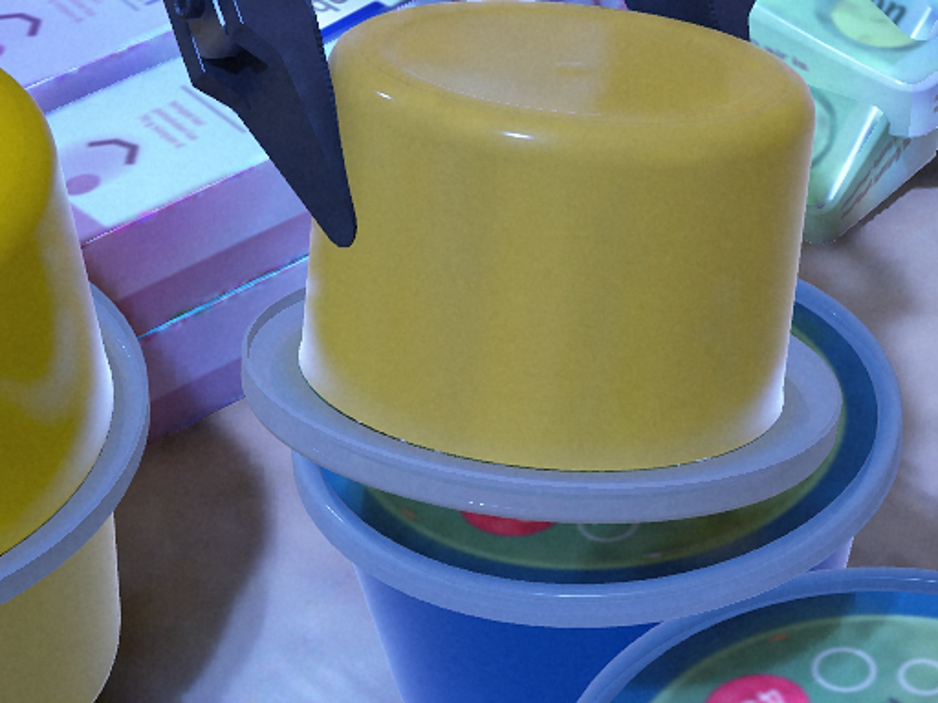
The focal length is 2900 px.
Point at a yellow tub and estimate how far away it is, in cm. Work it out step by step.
Pixel: (506, 151)
Edges: (355, 216), (798, 261)
Size in pixels = √((798 − 355)² + (261 − 216)²) = 445 px
True size ≈ 6.9 cm
Distance from the camera = focal length × true size ÷ size in pixels = 2900 × 6.9 ÷ 445 = 45.0 cm
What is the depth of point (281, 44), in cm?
44.1
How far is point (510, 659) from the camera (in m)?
0.514
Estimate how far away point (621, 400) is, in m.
0.436
